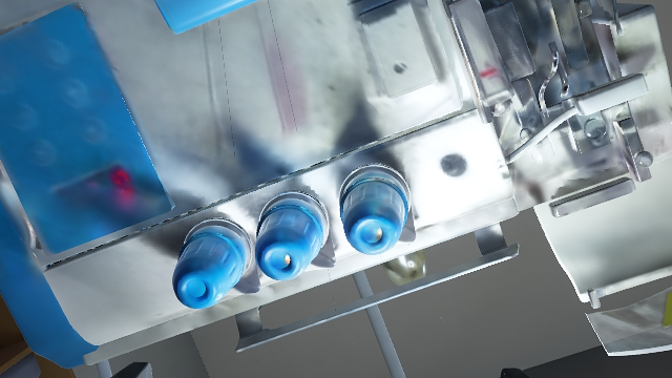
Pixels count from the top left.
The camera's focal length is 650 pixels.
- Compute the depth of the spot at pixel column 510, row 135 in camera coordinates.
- 9.4 inches
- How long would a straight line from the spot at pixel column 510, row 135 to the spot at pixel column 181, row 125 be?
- 4.7 inches
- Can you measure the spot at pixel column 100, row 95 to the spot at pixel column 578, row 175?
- 6.8 inches
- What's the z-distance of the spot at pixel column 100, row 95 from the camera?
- 9.0 inches
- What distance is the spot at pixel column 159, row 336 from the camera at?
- 10.3 inches
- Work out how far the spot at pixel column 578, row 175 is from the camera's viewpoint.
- 9.4 inches
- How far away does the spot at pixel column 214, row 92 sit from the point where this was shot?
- 8.9 inches
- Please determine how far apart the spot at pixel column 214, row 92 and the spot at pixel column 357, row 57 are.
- 2.0 inches
